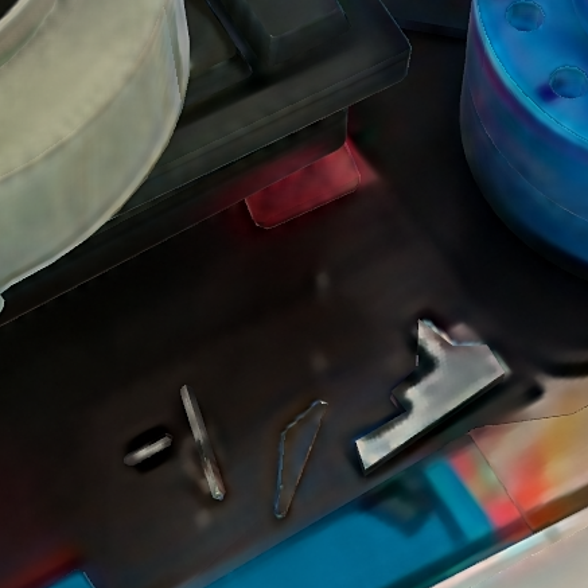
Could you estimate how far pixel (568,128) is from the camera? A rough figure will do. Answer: Approximately 0.37 meters
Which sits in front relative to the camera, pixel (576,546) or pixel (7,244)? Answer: Pixel (7,244)
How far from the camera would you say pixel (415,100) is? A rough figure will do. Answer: Approximately 0.42 meters
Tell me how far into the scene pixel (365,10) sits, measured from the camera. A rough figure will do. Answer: Approximately 0.37 meters
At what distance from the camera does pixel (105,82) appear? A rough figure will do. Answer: Approximately 0.28 meters
